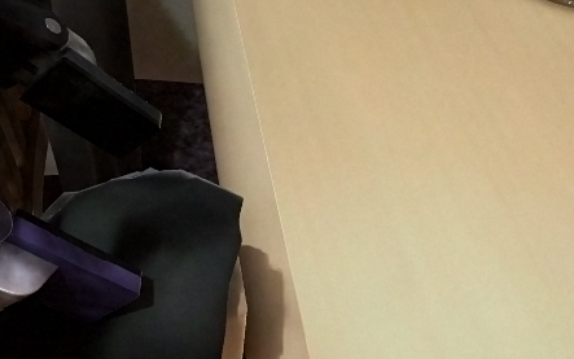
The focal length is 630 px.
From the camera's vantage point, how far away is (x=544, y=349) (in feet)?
1.073

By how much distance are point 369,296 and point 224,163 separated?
116 millimetres

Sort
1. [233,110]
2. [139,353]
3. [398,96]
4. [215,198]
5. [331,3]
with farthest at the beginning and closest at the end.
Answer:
[331,3] → [398,96] → [233,110] → [215,198] → [139,353]

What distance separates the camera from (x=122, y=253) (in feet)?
0.616

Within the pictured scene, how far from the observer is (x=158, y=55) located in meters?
0.975

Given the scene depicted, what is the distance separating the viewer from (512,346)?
1.063 feet

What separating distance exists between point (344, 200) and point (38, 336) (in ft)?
0.674

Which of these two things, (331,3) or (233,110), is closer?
(233,110)

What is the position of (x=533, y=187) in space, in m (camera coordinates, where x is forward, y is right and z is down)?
(0.404, 0.163, 0.005)

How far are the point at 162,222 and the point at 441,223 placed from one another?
8.55 inches

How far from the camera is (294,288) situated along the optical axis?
0.321 meters

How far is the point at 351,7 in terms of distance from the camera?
1.602ft

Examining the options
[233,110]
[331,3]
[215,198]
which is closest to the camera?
[215,198]

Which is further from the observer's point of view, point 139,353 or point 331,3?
point 331,3

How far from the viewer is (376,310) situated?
1.056ft

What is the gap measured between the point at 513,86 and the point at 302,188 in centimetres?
21.0

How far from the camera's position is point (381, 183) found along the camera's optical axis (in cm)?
37.8

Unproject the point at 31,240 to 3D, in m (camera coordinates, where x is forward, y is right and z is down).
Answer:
(0.150, -0.058, 0.014)

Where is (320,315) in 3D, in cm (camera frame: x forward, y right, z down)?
(31.4, 1.7, 6.8)

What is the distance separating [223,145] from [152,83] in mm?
485

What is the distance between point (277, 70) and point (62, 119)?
0.234m

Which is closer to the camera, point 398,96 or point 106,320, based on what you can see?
point 106,320

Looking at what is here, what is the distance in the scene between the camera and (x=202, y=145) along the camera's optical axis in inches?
30.92
